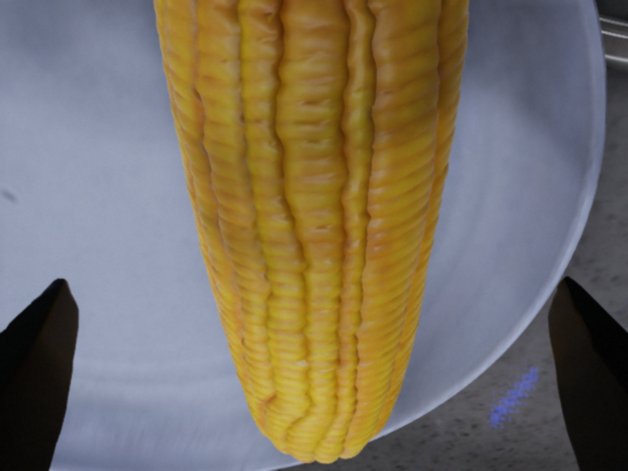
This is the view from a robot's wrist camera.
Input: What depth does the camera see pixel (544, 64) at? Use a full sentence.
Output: Pixel (544, 64) has a depth from the camera of 0.134 metres.
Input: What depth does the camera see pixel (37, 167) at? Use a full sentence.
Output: Pixel (37, 167) has a depth from the camera of 0.166 metres.
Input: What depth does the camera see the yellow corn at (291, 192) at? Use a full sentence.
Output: The yellow corn at (291, 192) has a depth from the camera of 0.107 metres.
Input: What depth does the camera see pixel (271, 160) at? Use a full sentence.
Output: Pixel (271, 160) has a depth from the camera of 0.103 metres.
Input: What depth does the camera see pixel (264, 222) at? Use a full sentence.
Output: Pixel (264, 222) has a depth from the camera of 0.112 metres.
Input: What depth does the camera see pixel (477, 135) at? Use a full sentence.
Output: Pixel (477, 135) has a depth from the camera of 0.156 metres.
